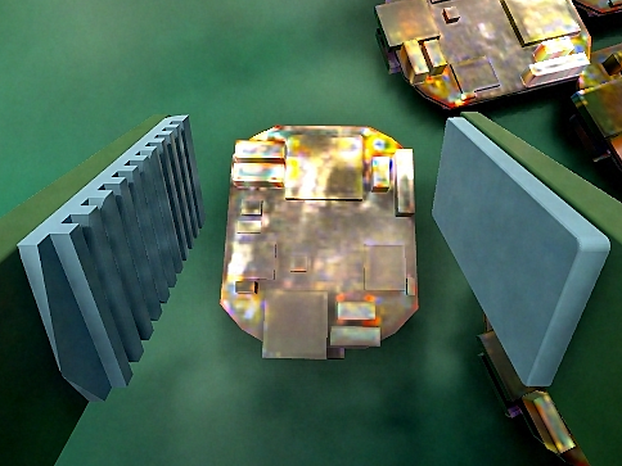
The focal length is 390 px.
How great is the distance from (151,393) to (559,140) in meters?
0.141

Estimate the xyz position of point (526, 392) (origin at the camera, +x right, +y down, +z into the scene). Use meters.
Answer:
(0.048, 0.035, 0.088)

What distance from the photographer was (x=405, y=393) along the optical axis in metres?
0.105

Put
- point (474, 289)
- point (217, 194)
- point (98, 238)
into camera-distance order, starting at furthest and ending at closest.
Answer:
point (217, 194)
point (474, 289)
point (98, 238)

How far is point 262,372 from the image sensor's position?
4.19 inches

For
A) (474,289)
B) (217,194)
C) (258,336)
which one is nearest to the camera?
(474,289)

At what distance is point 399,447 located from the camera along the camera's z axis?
10.2 cm

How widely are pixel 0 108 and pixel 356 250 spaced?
122 mm

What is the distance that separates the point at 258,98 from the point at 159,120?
5.7cm

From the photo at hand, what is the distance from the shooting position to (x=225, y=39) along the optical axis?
5.13 inches

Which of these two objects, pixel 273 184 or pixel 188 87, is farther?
pixel 188 87

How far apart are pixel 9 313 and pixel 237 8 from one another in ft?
0.422

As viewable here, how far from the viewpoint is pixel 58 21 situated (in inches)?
5.20

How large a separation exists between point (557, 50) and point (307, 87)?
0.073 meters

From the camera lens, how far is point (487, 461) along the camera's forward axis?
0.102 metres

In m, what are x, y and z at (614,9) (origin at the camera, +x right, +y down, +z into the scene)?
(0.093, -0.069, 0.115)

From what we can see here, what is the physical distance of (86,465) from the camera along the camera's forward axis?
102 mm

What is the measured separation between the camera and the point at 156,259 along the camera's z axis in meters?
0.062

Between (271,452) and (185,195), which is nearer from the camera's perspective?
(185,195)

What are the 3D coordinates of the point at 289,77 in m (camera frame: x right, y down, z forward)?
(-0.007, -0.052, 0.127)

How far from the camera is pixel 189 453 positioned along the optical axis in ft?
0.336

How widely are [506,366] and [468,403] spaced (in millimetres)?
21

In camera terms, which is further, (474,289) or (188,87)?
(188,87)
